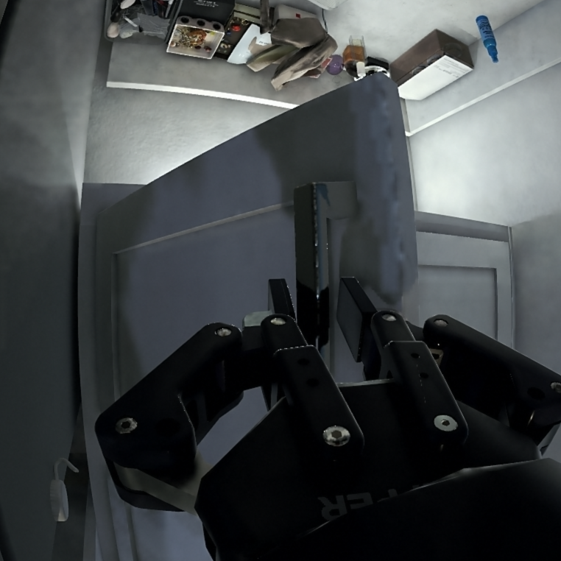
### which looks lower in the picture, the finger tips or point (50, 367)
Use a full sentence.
Point (50, 367) is lower in the picture.

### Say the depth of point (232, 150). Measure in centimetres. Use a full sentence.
The range from the camera to point (232, 150) is 25.1 centimeters.

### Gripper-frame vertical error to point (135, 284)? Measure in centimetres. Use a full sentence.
For the arm to point straight at point (135, 284), its up/down shift in gripper coordinates is 7.6 centimeters down.

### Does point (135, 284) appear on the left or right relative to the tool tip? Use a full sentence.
Measured against the claw, point (135, 284) lies left.

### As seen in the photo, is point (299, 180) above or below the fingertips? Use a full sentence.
Point (299, 180) appears above the fingertips in the photo.

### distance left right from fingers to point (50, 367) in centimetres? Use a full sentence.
Laterally, point (50, 367) lies away from the gripper tips by 18.6 centimeters left.

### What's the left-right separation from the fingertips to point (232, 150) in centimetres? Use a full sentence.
The left/right gap between the gripper fingers and point (232, 150) measures 3.6 centimeters left.

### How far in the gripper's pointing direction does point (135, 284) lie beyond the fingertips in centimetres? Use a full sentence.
The approach-axis offset between the TCP and point (135, 284) is 19.1 centimeters.

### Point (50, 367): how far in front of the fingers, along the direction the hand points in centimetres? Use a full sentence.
The approach-axis offset between the TCP and point (50, 367) is 8.1 centimeters.

